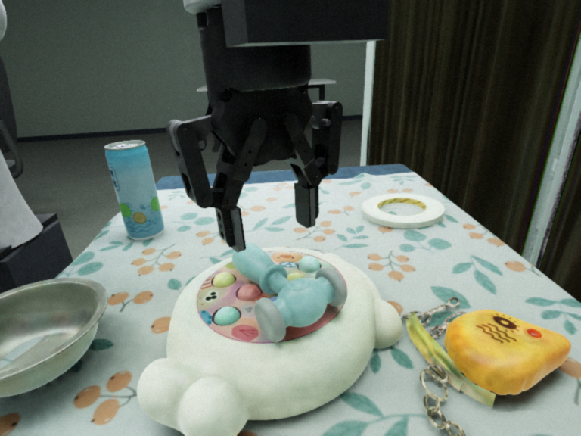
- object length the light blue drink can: 149mm
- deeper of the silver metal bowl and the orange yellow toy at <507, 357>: the silver metal bowl
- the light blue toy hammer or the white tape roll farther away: the white tape roll
